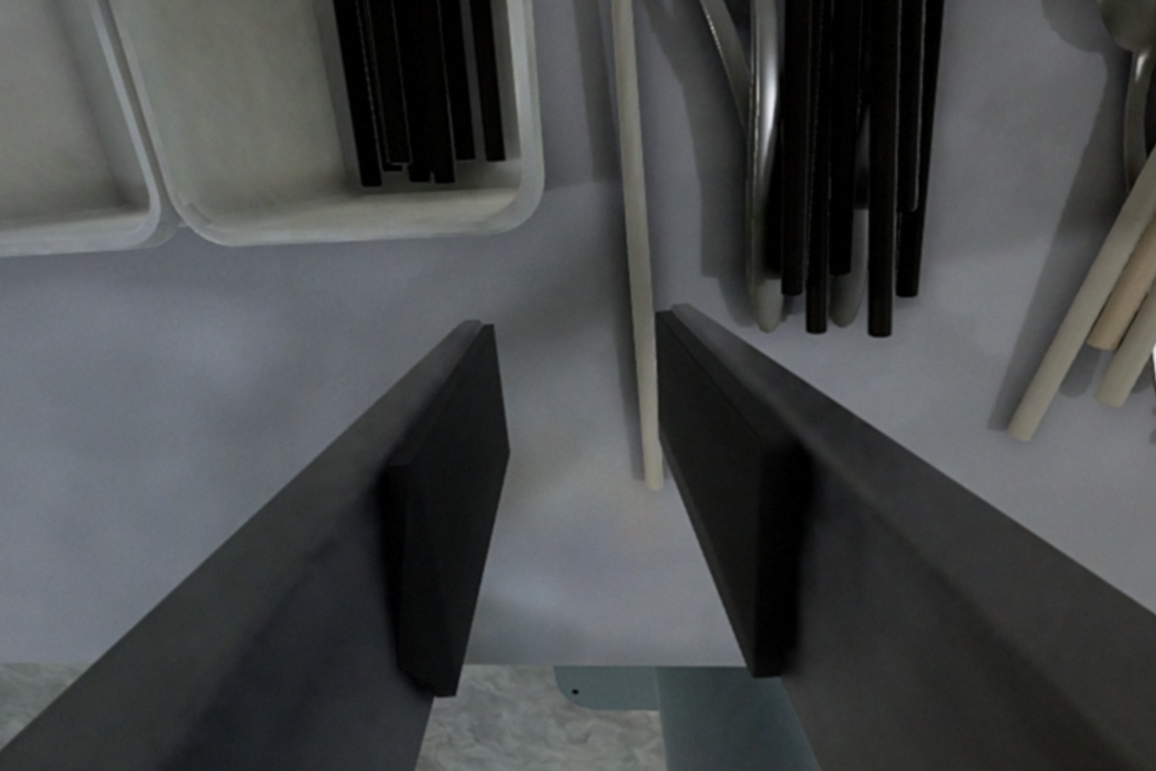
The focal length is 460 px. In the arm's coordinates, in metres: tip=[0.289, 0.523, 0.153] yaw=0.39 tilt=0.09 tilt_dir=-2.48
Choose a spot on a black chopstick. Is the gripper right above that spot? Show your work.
Black chopstick: at (443, 151)
Where the gripper would land: (593, 291)
Offset right in the image ≈ -0.045 m
Offset up in the image ≈ 0.052 m
Image right, in the arm's axes = (cos(yaw), sin(yaw)) = (cos(0.39), sin(0.39)) = (0.925, 0.380)
Image up, in the arm's axes = (-sin(yaw), cos(yaw)) = (-0.380, 0.925)
Move = offset right · image right + offset up · image up = -0.045 · (0.925, 0.380) + 0.052 · (-0.380, 0.925) = (-0.061, 0.031) m
Goal = tip + move = (0.289, 0.523) + (-0.061, 0.031) = (0.228, 0.554) m
Distance to move = √((-0.061)² + 0.031²) = 0.068 m
Lined up (within 0.02 m)? 0.068 ≥ 0.02, so no
